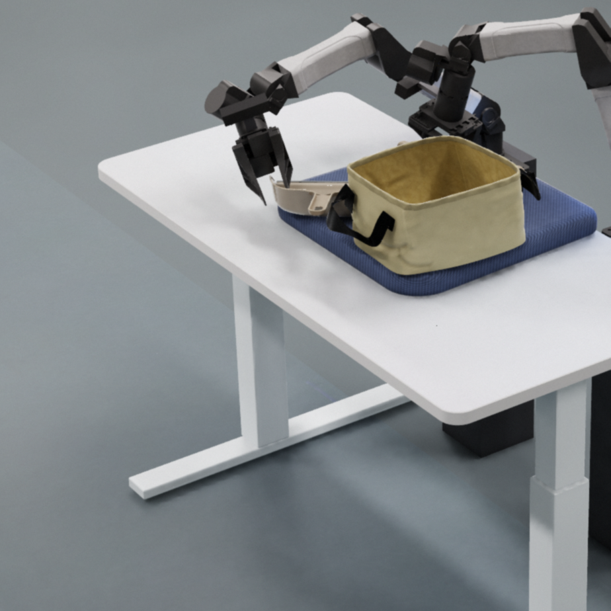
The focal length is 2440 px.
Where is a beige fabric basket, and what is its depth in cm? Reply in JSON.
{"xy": [440, 202], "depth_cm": 418.4}
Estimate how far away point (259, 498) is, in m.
5.061
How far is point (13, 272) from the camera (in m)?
6.011
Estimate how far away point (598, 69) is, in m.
4.363
